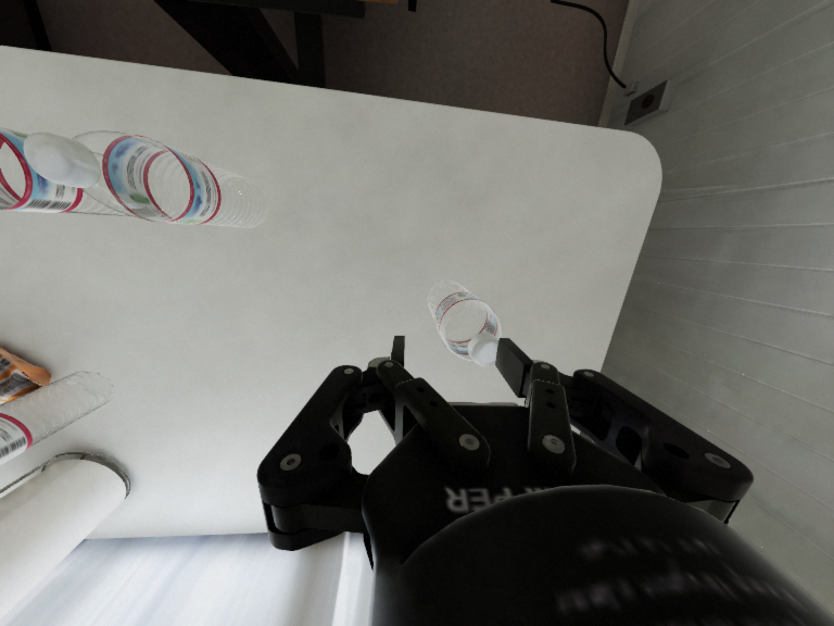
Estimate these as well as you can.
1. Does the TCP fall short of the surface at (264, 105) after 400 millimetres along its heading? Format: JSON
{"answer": false}
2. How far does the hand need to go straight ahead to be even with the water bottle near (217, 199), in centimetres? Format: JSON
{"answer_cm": 11.0}
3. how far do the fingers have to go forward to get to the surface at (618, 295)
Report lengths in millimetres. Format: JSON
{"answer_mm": 235}
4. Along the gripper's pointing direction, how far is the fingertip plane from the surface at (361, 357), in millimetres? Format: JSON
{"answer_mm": 219}
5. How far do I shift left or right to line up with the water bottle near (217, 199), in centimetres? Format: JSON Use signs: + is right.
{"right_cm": -21.3}
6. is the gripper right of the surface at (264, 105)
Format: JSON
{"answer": true}
